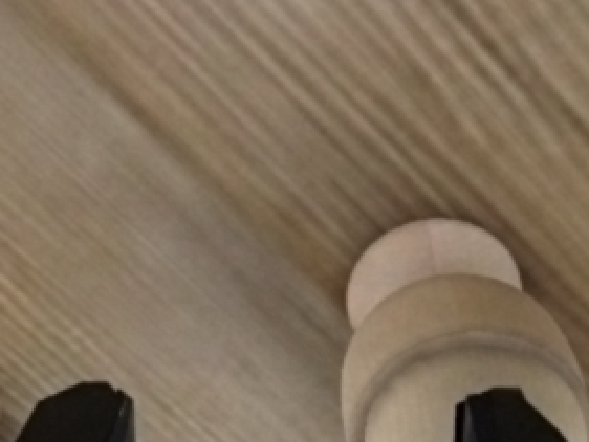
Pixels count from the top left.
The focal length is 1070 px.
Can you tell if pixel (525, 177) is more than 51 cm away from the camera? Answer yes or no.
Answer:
No.
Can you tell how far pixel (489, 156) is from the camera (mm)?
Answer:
Around 245 mm.
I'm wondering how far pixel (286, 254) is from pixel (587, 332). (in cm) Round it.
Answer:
Around 8 cm.
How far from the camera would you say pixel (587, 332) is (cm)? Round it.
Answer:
Around 27 cm.
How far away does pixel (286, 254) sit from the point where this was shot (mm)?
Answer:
Around 255 mm.
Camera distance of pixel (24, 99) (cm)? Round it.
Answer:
Around 24 cm.
